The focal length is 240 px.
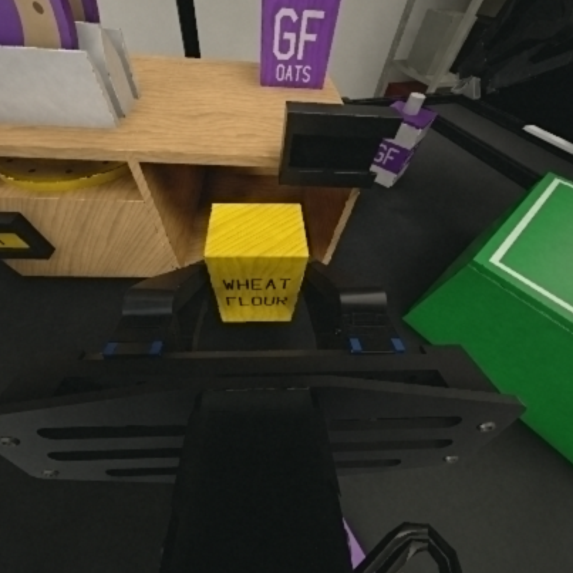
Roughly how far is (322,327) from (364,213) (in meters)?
0.220

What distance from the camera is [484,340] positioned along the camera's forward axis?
0.188 meters

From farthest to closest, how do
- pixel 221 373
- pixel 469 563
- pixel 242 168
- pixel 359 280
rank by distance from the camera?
pixel 242 168
pixel 469 563
pixel 359 280
pixel 221 373

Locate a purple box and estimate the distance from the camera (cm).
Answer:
[299, 20], 14.8 cm

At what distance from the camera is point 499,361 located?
189mm

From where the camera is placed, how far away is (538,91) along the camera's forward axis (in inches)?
18.46

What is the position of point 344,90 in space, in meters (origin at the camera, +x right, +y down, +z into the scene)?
(0.366, -1.313, 1.489)

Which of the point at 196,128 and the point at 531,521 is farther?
the point at 531,521

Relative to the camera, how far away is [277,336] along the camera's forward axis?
0.210 m

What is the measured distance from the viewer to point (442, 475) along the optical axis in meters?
0.181

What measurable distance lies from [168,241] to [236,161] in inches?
3.53

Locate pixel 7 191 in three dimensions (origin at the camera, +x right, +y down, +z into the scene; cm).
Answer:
(-18.2, -6.3, 13.4)

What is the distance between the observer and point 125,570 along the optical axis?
0.137 metres

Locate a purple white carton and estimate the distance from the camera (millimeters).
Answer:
(422,120), 275 millimeters

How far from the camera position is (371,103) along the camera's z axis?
0.462 meters

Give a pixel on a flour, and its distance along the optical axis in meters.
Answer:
(258,255), 0.113 meters

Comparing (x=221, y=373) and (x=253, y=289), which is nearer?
(x=221, y=373)

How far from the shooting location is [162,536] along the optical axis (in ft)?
0.475

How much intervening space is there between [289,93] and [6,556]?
1.091 feet

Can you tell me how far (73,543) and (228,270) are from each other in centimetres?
16.8
